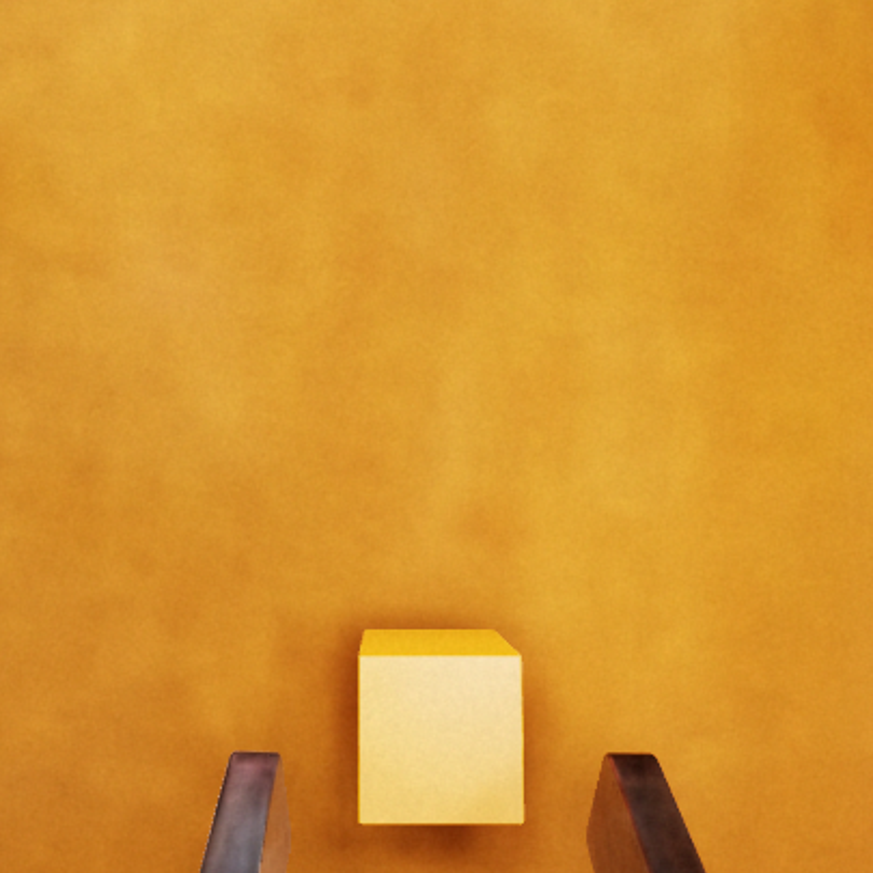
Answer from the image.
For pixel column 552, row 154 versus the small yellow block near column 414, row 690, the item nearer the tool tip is the small yellow block near column 414, row 690.
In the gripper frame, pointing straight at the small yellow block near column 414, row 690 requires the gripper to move up.
